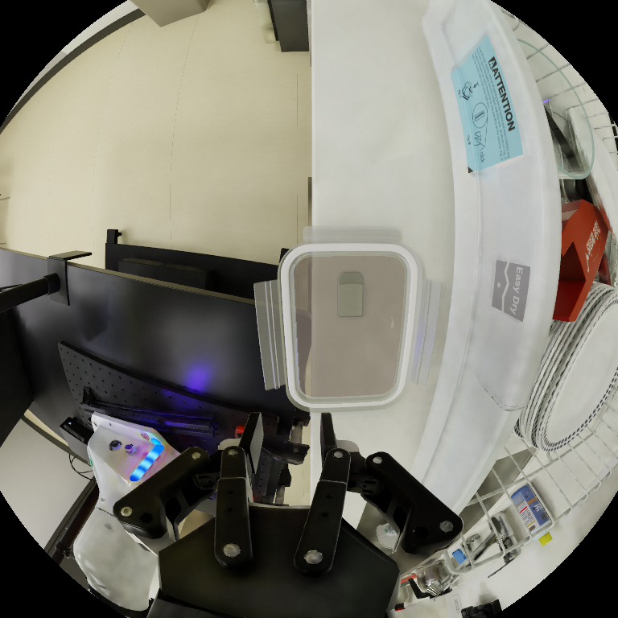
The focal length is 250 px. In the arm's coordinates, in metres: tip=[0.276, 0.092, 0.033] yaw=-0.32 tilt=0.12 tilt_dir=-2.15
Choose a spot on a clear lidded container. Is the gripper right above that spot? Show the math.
Clear lidded container: pixel (352, 312)
Spot straight below the gripper: (300, 355)
Gap right in the image ≈ 0.049 m
Gap up in the image ≈ 0.047 m
Image right, in the arm's axes = (cos(yaw), sin(yaw)) = (cos(-0.32), sin(-0.32)) = (0.949, -0.315)
Image up, in the arm's axes = (-sin(yaw), cos(yaw)) = (0.315, 0.949)
Move = gap right * image right + gap up * image up = 0.049 * (0.949, -0.315) + 0.047 * (0.315, 0.949) = (0.061, 0.029) m
Goal = tip + move = (0.276, 0.092) + (0.061, 0.029) = (0.337, 0.121) m
Length of the move = sqrt(0.061^2 + 0.029^2) = 0.068 m
Lined up (within 0.02 m)? 0.068 >= 0.02, so no
